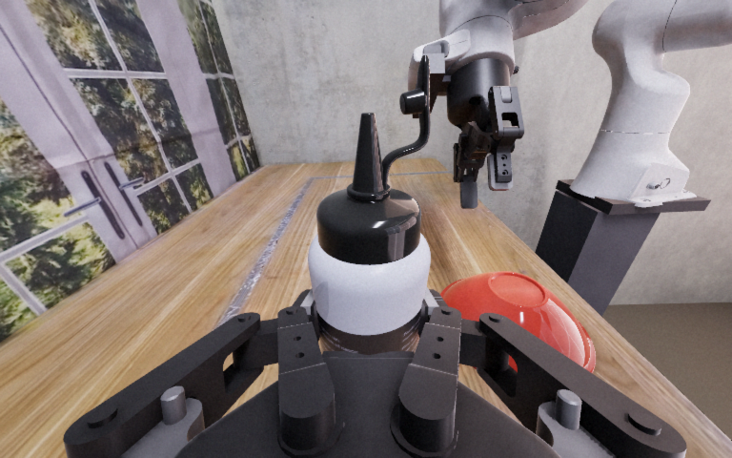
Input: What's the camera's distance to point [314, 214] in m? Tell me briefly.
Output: About 0.605 meters.
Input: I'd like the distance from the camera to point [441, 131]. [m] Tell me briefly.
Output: Maybe 1.014 meters.
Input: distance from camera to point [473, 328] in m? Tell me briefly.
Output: 0.104 meters or so.
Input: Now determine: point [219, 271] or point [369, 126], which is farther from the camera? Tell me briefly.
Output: That's point [219, 271].
